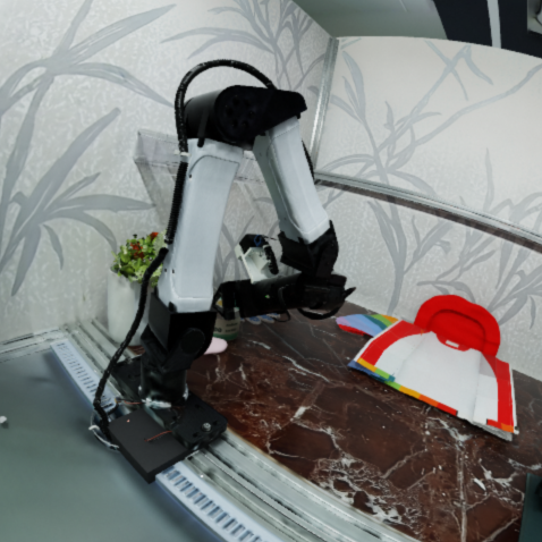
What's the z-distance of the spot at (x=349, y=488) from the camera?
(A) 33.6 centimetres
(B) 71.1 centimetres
(A) 33.6 centimetres
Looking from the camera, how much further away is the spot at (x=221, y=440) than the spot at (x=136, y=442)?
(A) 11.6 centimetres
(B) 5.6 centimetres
(B) 5.6 centimetres
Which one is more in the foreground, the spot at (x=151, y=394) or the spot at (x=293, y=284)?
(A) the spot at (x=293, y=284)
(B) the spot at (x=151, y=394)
(B) the spot at (x=151, y=394)
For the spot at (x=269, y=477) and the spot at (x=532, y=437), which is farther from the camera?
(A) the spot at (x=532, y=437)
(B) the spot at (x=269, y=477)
(A) the spot at (x=532, y=437)
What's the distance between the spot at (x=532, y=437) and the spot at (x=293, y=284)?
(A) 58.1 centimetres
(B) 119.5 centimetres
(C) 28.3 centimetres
(A) 58.1 centimetres
